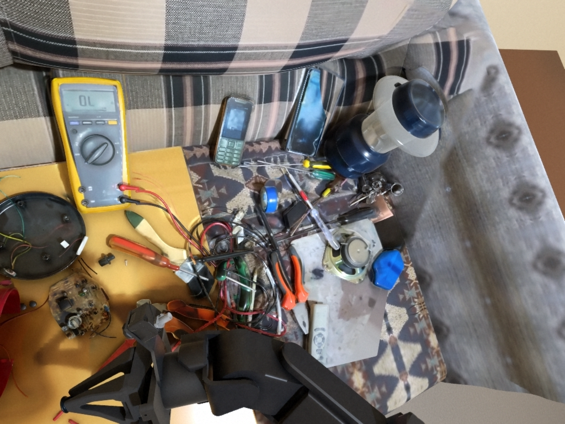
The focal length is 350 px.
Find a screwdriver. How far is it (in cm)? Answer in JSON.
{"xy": [324, 228], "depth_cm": 67.1}
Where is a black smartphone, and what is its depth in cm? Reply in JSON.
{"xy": [304, 111], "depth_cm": 67.2}
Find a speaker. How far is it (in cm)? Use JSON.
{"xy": [334, 263], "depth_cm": 68.3}
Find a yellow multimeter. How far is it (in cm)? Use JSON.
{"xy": [92, 113], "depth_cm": 47.6}
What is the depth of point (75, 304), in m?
0.485
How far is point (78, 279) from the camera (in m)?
0.494
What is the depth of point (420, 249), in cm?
75.3
